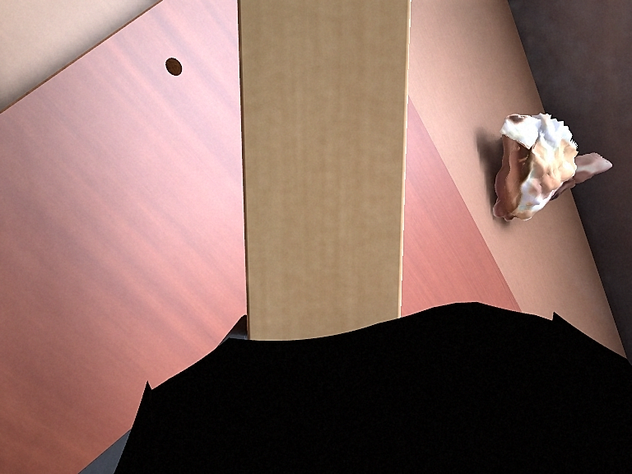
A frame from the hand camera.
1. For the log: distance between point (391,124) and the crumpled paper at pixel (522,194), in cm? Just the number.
38
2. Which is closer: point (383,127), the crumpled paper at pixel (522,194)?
point (383,127)
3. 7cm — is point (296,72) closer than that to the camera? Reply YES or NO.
NO.
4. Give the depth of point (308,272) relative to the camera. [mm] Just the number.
110
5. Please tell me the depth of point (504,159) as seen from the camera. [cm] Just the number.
46
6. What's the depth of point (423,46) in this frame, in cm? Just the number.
38
